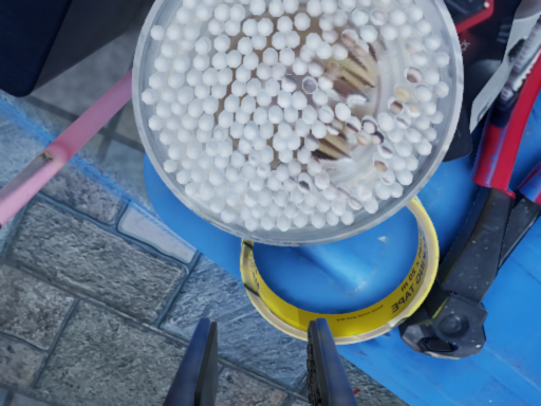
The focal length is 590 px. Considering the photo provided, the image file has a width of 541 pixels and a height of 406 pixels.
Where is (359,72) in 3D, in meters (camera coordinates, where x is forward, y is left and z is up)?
(0.182, -0.028, 0.040)

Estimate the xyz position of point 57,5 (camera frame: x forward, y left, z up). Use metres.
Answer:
(0.402, 0.146, 0.135)

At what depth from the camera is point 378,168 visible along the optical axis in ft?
0.602

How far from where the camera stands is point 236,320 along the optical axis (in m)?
0.891

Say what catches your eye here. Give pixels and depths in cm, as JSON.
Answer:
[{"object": "yellow tape roll", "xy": [421, 276], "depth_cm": 26.6}]

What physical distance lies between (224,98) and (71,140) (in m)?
0.283

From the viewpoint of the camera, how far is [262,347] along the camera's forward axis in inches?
35.87

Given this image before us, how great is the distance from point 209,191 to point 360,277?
0.122 metres

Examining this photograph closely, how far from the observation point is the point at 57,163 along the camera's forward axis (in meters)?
0.419

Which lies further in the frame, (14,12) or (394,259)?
(14,12)

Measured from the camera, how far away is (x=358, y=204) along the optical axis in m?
0.189

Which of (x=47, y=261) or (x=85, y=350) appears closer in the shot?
(x=47, y=261)

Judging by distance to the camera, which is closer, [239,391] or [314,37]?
[314,37]

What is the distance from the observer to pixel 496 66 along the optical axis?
221 mm

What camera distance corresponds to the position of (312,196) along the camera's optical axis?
7.35 inches

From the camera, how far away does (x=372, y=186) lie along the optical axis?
0.197 metres

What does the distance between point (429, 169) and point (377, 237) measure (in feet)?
0.303

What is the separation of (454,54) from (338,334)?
150mm
